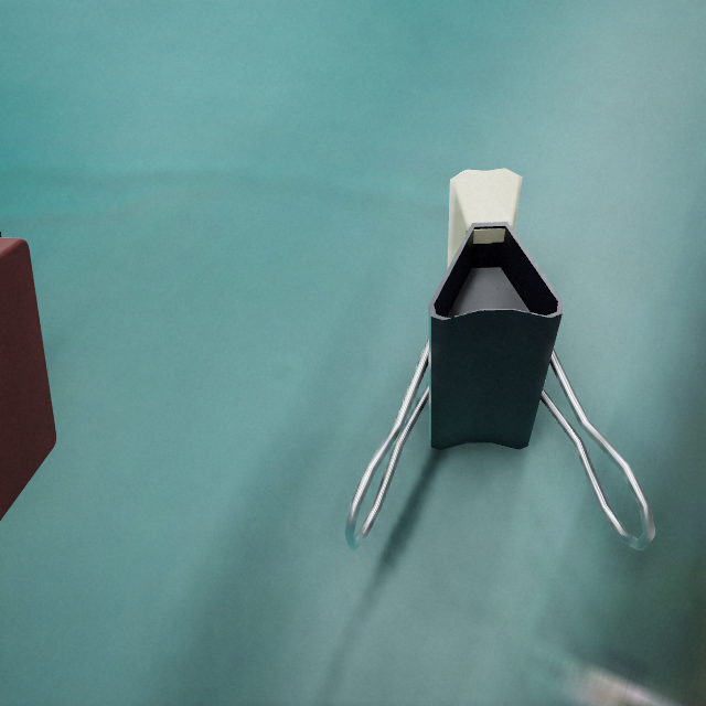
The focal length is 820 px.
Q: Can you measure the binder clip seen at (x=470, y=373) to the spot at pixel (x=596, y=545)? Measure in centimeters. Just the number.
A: 3.6
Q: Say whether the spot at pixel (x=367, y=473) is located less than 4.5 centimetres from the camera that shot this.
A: No.
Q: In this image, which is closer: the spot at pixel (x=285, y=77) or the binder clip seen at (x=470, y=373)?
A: binder clip seen at (x=470, y=373)
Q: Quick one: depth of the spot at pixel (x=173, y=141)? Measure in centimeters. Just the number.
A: 18.2
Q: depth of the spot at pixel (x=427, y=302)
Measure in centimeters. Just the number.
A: 15.3
